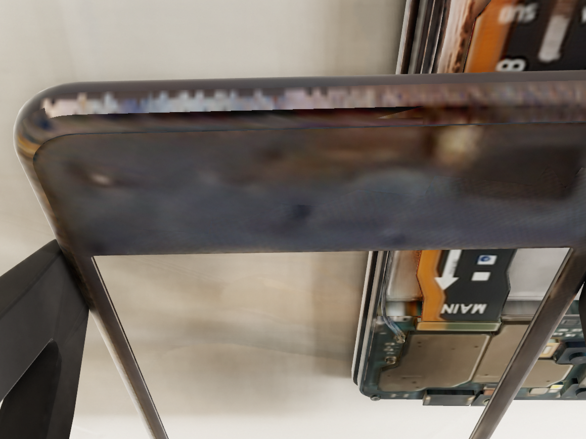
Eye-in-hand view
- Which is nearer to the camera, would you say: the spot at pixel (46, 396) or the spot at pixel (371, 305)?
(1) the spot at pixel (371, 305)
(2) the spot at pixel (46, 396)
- 2
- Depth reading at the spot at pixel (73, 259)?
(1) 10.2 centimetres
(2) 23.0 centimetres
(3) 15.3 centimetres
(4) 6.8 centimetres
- 1
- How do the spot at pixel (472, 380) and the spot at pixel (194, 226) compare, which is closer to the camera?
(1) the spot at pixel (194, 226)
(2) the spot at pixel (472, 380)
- 1
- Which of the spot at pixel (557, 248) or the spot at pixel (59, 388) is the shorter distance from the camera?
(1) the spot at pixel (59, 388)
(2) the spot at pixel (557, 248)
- 1
